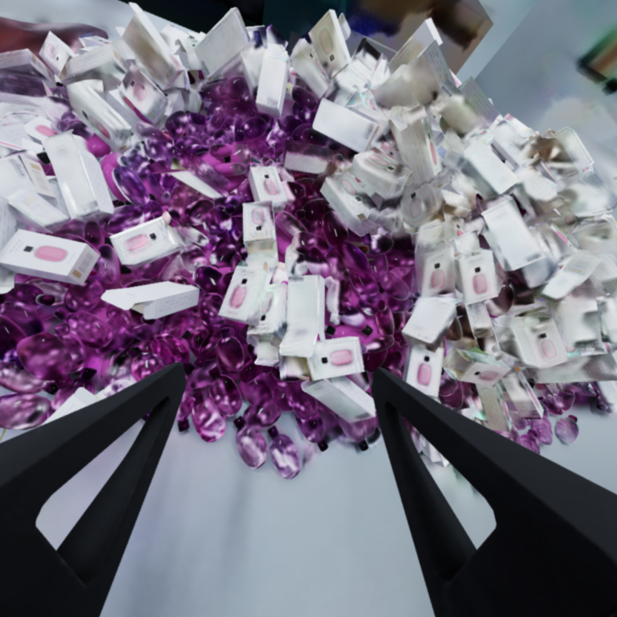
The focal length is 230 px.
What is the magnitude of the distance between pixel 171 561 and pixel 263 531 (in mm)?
115

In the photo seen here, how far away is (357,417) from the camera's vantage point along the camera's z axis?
364 millimetres

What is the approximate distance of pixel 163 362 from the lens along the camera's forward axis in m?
0.31

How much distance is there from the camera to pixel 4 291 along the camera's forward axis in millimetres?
241

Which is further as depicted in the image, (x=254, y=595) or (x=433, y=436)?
(x=254, y=595)

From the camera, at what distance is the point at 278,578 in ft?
1.07

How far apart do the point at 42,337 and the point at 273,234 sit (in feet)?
1.03

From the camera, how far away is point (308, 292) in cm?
31.4

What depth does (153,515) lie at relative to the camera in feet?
0.97

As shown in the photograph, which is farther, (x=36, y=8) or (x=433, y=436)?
(x=36, y=8)

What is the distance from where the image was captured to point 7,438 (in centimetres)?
26.1

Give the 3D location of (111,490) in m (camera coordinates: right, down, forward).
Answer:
(-0.065, 0.058, 0.072)

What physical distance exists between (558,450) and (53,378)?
0.95 metres

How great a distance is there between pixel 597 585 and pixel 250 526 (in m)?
0.41

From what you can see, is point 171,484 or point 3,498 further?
point 171,484

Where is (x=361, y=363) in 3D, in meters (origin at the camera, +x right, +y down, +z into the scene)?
(0.066, 0.070, 0.324)

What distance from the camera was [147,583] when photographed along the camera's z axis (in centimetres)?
27.7
